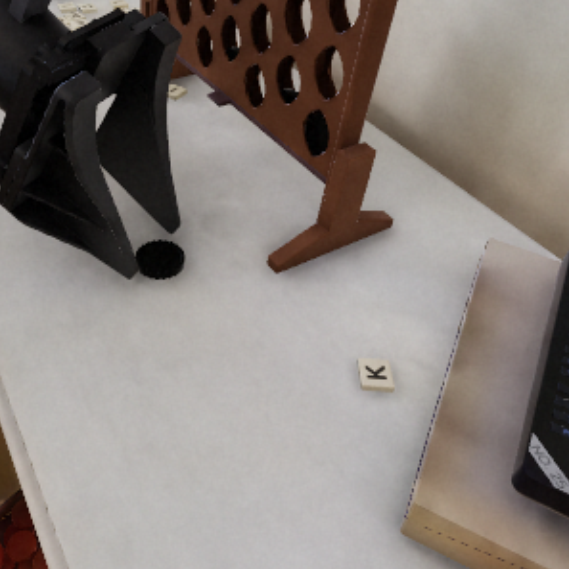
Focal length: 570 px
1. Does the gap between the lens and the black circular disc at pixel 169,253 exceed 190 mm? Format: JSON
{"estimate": true}
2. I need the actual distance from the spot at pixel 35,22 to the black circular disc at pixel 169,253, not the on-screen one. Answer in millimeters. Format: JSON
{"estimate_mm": 150}
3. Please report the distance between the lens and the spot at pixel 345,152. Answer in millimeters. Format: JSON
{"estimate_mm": 335}
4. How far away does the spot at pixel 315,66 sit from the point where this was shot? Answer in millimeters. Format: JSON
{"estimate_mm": 332}
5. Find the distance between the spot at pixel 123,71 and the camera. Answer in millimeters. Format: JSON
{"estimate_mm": 302}
